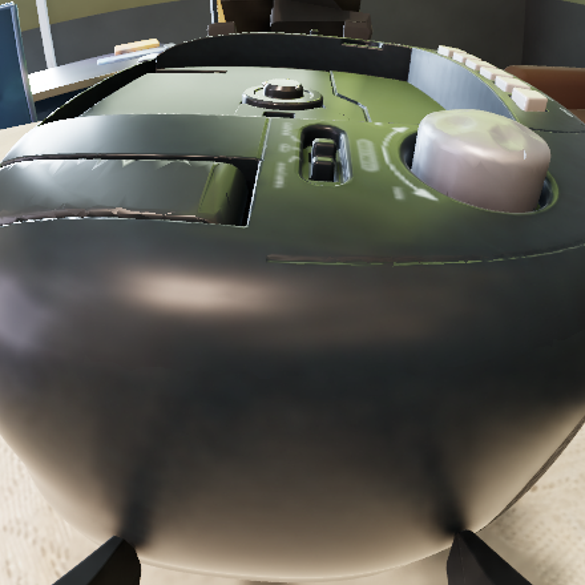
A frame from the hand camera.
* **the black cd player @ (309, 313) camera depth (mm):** 57
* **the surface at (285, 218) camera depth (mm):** 65
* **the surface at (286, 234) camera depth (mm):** 63
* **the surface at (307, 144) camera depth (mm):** 90
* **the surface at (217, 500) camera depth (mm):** 68
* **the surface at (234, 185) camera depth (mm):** 73
